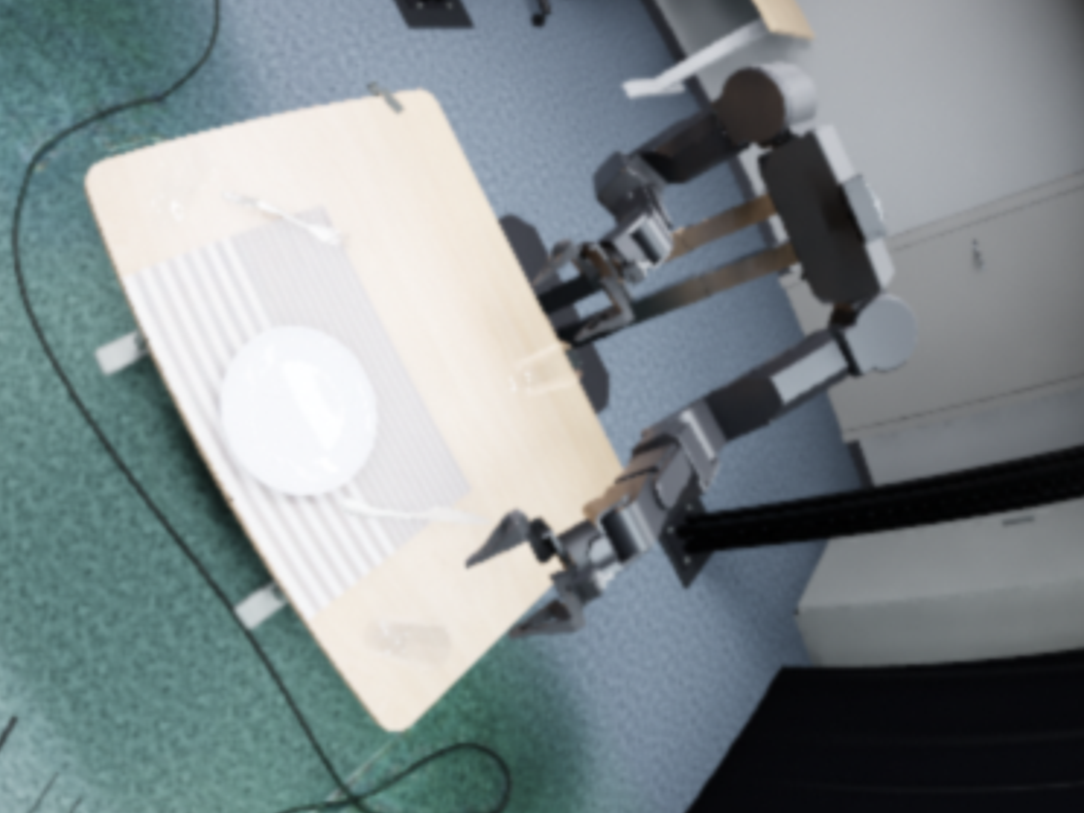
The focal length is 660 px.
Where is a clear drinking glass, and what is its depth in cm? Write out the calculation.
Pixel: (528, 380)
Opposite edges: (507, 383), (579, 359)
Span in pixels = sqrt((579 - 507)^2 + (383 - 359)^2) = 76 px
Physical span: about 11.3 cm
Depth = focal length * physical span / span in pixels = 660 * 11.3 / 76 = 98.1 cm
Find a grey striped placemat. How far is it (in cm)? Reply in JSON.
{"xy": [316, 560], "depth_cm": 71.6}
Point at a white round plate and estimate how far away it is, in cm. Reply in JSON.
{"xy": [295, 444], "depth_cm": 72.8}
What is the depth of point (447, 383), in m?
0.917
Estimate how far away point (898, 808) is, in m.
1.639
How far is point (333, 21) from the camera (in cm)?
175.1
